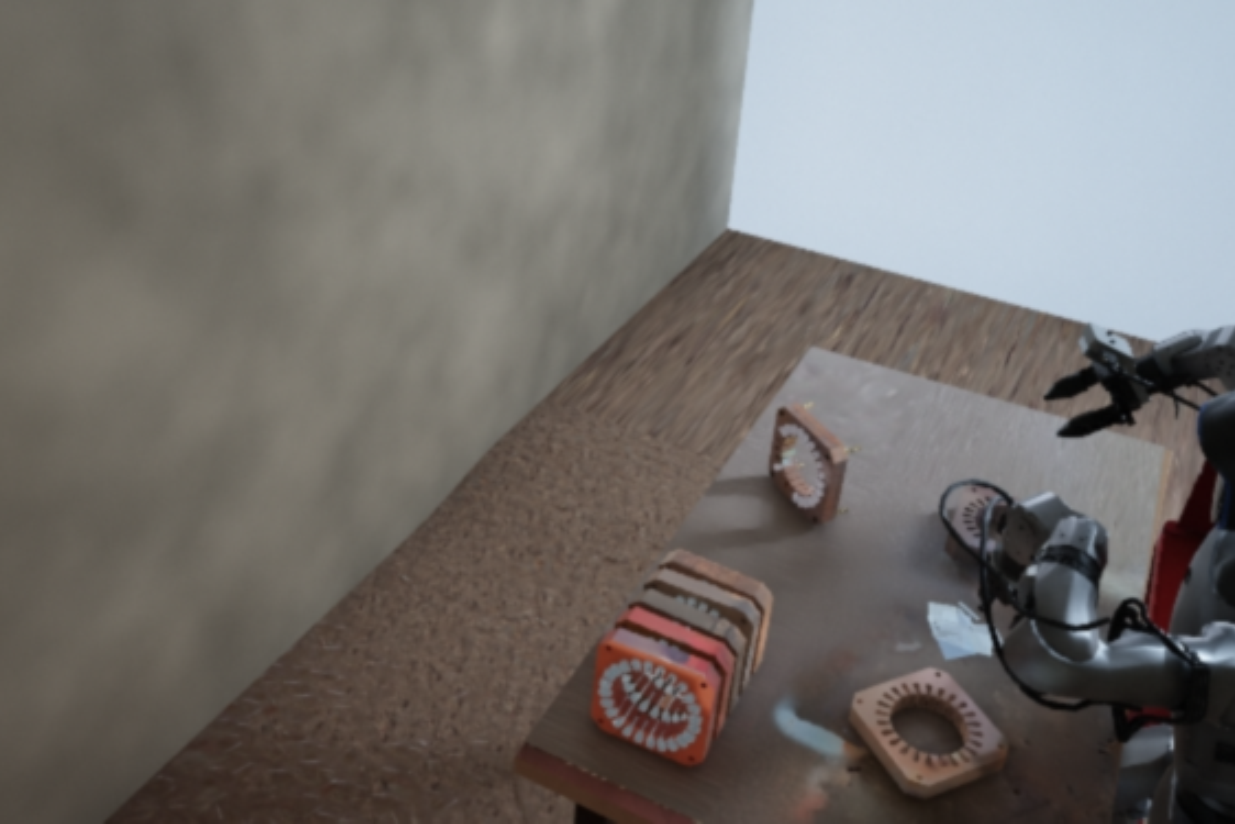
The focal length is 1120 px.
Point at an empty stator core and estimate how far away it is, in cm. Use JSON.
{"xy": [943, 772], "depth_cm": 114.9}
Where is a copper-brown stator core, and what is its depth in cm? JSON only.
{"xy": [827, 491], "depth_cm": 144.9}
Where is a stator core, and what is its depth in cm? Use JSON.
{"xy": [752, 587], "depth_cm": 121.3}
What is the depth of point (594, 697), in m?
1.19
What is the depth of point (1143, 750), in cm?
142.6
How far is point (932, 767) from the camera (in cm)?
115.3
